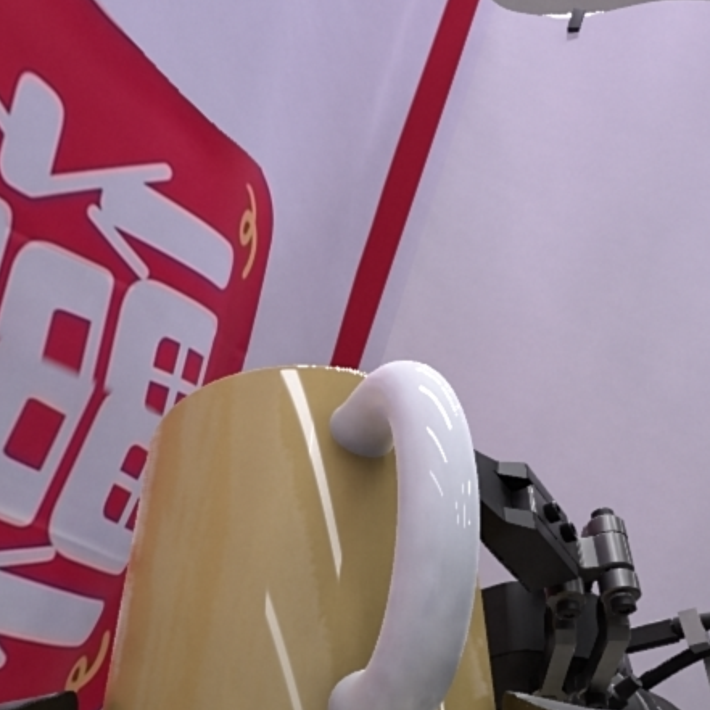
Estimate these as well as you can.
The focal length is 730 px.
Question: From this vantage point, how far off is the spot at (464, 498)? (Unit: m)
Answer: 0.107 meters.

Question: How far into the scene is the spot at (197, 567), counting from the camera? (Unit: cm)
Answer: The spot at (197, 567) sits about 13.6 centimeters away.

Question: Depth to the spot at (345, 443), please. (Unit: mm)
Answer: Approximately 152 millimeters.

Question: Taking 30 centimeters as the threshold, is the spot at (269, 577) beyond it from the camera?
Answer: No.

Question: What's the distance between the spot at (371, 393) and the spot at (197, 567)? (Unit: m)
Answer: That's roughly 0.047 meters.

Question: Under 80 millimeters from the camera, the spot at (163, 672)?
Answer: No.

